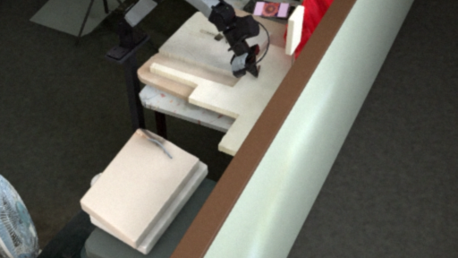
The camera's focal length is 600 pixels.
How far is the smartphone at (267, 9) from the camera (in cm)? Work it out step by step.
Real size ≈ 15.0 cm
Opposite edges: (253, 9), (288, 10)
Size in pixels = sqrt((288 - 253)^2 + (10 - 9)^2) = 35 px
Distance from the camera = focal length * real size / size in pixels = 600 * 15.0 / 35 = 257.1 cm
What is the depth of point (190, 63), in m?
2.323
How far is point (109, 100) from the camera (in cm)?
327.1
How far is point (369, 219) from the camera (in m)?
2.648
